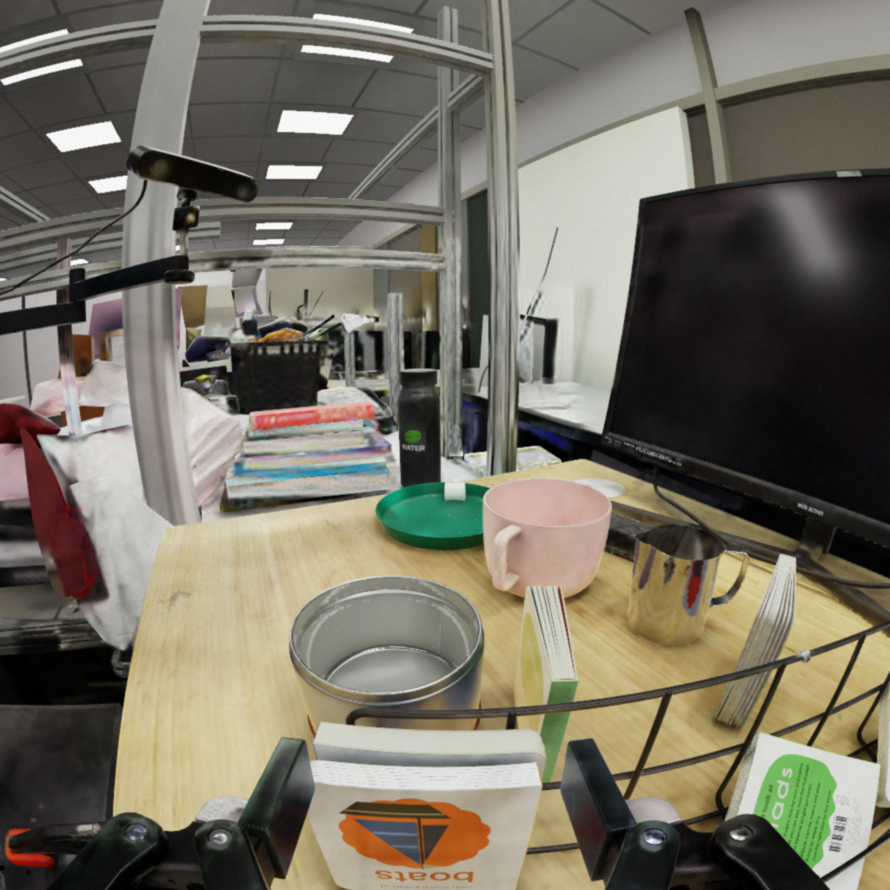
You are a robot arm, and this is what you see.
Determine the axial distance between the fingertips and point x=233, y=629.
23.6 cm
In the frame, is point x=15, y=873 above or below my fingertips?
below
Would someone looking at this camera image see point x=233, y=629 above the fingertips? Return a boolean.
true
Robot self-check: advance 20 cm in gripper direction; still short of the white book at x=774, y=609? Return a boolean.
false
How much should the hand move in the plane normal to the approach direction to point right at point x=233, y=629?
left by 18.9 cm, then down by 7.8 cm
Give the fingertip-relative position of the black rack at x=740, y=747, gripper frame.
right by 16.1 cm, then down by 7.1 cm, then forward by 5.1 cm
